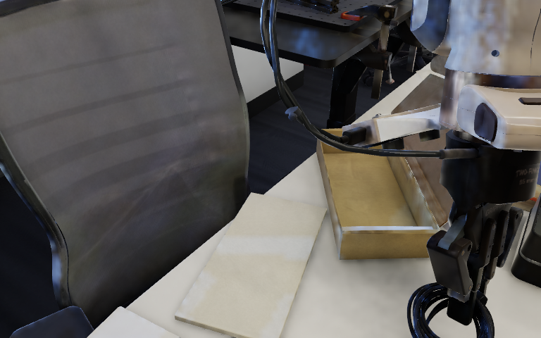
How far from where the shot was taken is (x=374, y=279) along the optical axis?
0.572 m

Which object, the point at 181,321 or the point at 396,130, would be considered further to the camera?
the point at 181,321

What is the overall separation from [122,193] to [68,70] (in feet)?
0.681

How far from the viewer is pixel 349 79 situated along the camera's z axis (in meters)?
0.980

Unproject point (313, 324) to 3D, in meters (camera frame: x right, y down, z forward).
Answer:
(0.048, 0.171, 0.517)

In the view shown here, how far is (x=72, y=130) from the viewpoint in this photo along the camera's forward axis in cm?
68.4

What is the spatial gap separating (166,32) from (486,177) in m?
0.598

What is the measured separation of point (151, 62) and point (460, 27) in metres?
0.551

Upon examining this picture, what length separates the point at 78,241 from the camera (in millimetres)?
700

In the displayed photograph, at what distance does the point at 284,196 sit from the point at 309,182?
5.5 centimetres

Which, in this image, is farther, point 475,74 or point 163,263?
point 163,263

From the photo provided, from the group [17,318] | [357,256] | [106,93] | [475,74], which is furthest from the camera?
[17,318]

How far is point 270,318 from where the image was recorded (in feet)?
1.676

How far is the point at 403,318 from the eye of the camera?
52.5 centimetres

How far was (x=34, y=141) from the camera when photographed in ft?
2.075

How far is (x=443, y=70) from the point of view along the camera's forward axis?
29.12 inches

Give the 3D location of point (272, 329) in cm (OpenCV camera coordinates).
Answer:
(0.3, 17.1, 49.9)
